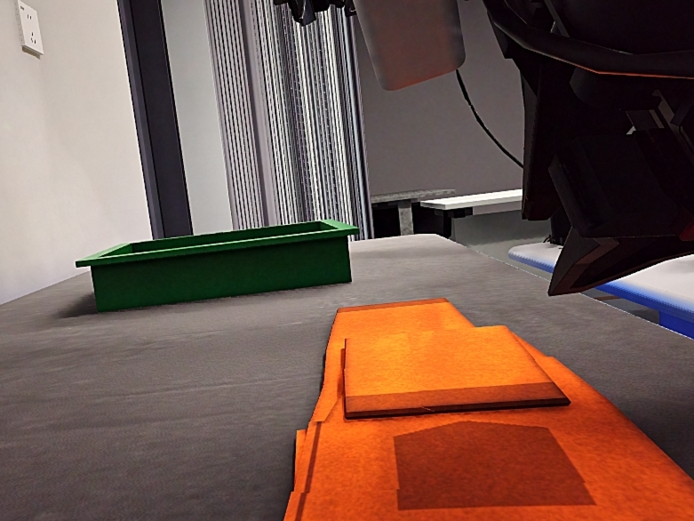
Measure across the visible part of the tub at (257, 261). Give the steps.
Physical span ≈ 33.1 cm
Opposite edges: (92, 280), (348, 249)
Apparent span = √((348 - 92)² + (280 - 249)²) = 258 px
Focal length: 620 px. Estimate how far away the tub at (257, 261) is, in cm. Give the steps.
Distance from the camera = focal length × physical span / apparent span = 620 × 33.1 / 258 = 79.5 cm
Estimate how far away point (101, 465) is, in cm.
32.2
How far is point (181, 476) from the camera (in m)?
0.297
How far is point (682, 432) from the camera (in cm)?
27.7
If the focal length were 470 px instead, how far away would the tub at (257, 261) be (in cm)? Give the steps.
Distance from the camera = focal length × physical span / apparent span = 470 × 33.1 / 258 = 60.3 cm
